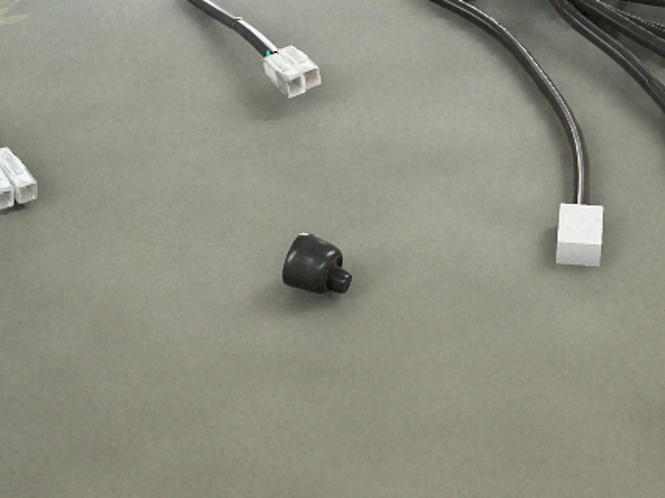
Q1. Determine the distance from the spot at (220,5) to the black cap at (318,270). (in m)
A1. 0.220

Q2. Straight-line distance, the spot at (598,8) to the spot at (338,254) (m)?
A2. 0.212

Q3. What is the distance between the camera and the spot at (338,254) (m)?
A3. 0.723

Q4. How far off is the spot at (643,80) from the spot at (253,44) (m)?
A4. 0.155

